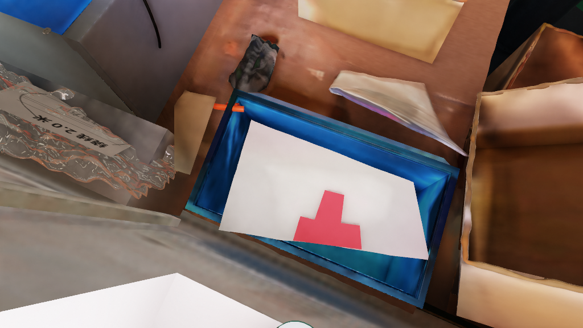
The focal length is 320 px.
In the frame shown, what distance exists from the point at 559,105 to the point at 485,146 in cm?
11.9

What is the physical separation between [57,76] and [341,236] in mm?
651

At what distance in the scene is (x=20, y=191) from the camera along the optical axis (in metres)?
0.215

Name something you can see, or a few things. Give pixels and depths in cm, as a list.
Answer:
- white bag [413,115]: 49.7 cm

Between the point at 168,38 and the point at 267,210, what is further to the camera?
the point at 168,38

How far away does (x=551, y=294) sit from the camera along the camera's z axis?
0.922 ft

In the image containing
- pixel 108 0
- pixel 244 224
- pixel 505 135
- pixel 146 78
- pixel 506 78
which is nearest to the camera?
pixel 244 224

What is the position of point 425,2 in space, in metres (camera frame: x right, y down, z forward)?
(0.231, -0.279, 0.557)

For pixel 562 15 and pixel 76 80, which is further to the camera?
pixel 562 15

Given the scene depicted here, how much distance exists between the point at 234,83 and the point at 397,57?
364 mm

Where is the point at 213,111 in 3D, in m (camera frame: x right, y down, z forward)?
(-0.171, -0.114, 0.703)

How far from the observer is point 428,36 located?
0.628m

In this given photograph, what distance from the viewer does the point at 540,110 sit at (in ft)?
1.567

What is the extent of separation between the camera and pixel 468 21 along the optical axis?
0.720 metres

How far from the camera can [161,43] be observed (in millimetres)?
624

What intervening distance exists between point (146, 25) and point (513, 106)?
61.8 centimetres

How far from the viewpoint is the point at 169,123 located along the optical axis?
2.303 feet

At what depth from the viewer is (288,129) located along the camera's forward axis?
1.744 feet
